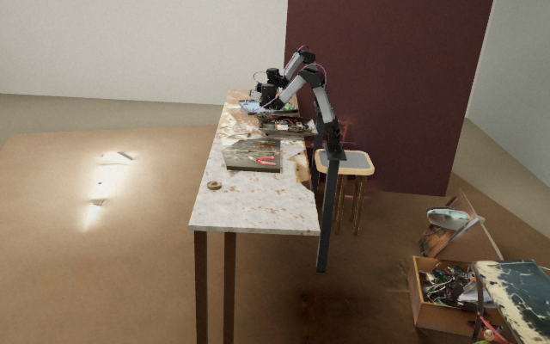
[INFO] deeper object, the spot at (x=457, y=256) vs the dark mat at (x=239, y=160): The spot at (x=457, y=256)
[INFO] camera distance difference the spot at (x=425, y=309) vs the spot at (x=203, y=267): 0.5 metres
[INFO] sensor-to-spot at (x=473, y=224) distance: 2.6 metres
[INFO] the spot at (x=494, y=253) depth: 2.6 metres
